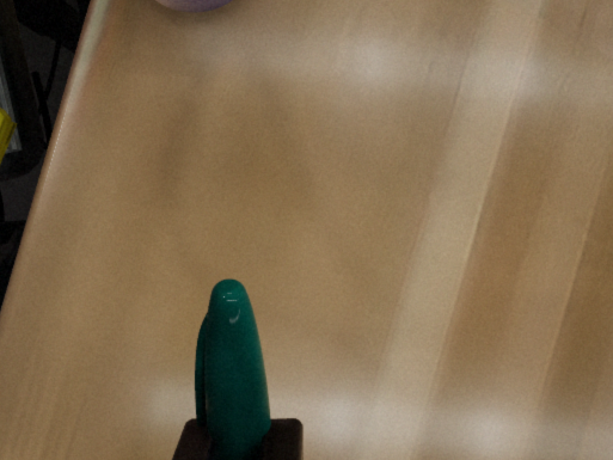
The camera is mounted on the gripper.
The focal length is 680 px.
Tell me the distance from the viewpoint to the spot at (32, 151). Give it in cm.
37.3
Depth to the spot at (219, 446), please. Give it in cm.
12.7
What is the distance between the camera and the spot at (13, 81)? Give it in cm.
36.0
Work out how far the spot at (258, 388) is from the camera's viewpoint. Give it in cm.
12.2
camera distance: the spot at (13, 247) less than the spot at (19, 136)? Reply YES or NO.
NO.
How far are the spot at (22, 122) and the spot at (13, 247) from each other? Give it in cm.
10.1
